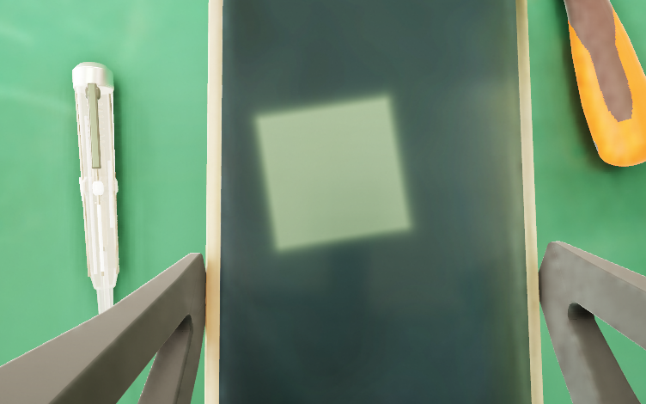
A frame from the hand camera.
Figure out whether the small screwdriver at (87, 85) or the spot at pixel (326, 308) is nearer the camera.
It looks like the spot at pixel (326, 308) is nearer.
How far is the spot at pixel (286, 22) from where the picture was taken?
Maybe 11.1 centimeters.
Q: distance between the orange screwdriver at (597, 59) and the small screwdriver at (87, 85)?
About 20.6 centimeters.
Where along the depth axis is the spot at pixel (289, 402), counting from the camera?
That's 10.7 centimeters.
So how far is the spot at pixel (288, 321) from the spot at pixel (326, 308)?
About 1.0 centimeters, straight-line.
Measured from the camera, is the spot at pixel (288, 321) farther than the orange screwdriver at (597, 59)?
No.
please estimate depth for the spot at pixel (355, 117)
Estimated at 11.0 centimeters.
